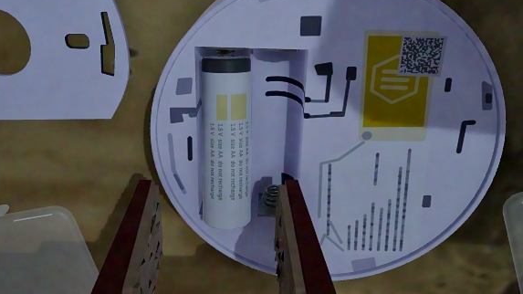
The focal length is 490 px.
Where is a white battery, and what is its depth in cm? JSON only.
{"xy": [231, 105], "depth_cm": 13.2}
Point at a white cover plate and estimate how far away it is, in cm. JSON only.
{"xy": [46, 15], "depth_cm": 16.9}
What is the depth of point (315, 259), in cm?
10.5
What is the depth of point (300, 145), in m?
0.143
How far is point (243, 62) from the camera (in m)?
0.132
